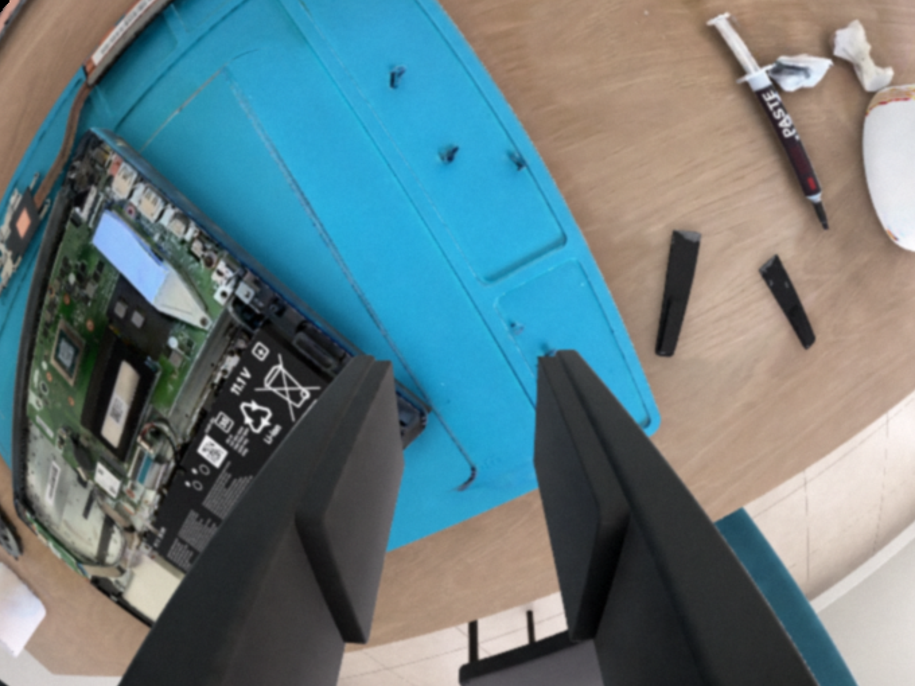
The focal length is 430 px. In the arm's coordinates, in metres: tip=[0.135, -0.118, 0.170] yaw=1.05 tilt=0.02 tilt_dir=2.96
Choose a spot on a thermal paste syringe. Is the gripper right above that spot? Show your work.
Thermal paste syringe: pixel (782, 124)
Going straight down, the gripper lands at: (471, 297)
Error right in the image ≈ 0.144 m
Error up in the image ≈ 0.091 m
Image right, in the arm's axes = (cos(yaw), sin(yaw)) = (cos(1.05), sin(1.05)) = (0.498, 0.867)
Image up, in the arm's axes = (-sin(yaw), cos(yaw)) = (-0.867, 0.498)
Move = error right × image right + error up × image up = 0.144 × (0.498, 0.867) + 0.091 × (-0.867, 0.498) = (-0.007, 0.170) m
Target = tip + move = (0.135, -0.118) + (-0.007, 0.170) = (0.128, 0.052) m
Distance to move = √((-0.007)² + 0.170²) = 0.170 m
Lined up (within 0.02 m)? 0.170 ≥ 0.02, so no
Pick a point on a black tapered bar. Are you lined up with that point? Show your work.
Black tapered bar: pixel (670, 327)
Going straight down, the gripper lands at: (471, 297)
Error right in the image ≈ 0.092 m
Error up in the image ≈ -0.013 m
Image right, in the arm's axes = (cos(yaw), sin(yaw)) = (cos(1.05), sin(1.05)) = (0.498, 0.867)
Image up, in the arm's axes = (-sin(yaw), cos(yaw)) = (-0.867, 0.498)
Move = error right × image right + error up × image up = 0.092 × (0.498, 0.867) + (-0.013) × (-0.867, 0.498) = (0.057, 0.073) m
Target = tip + move = (0.135, -0.118) + (0.057, 0.073) = (0.192, -0.045) m
Distance to move = √(0.057² + 0.073²) = 0.093 m
Lined up (within 0.02 m)? 0.093 ≥ 0.02, so no
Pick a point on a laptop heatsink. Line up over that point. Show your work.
Laptop heatsink: pixel (55, 170)
Going straight down, the gripper lands at: (471, 297)
Error right in the image ≈ -0.233 m
Error up in the image ≈ 0.104 m
Image right, in the arm's axes = (cos(yaw), sin(yaw)) = (cos(1.05), sin(1.05)) = (0.498, 0.867)
Image up, in the arm's axes = (-sin(yaw), cos(yaw)) = (-0.867, 0.498)
Move = error right × image right + error up × image up = -0.233 × (0.498, 0.867) + 0.104 × (-0.867, 0.498) = (-0.206, -0.150) m
Target = tip + move = (0.135, -0.118) + (-0.206, -0.150) = (-0.071, -0.268) m
Distance to move = √((-0.206)² + (-0.150)²) = 0.255 m
Lined up to begin with (within 0.02 m)? 0.255 ≥ 0.02, so no
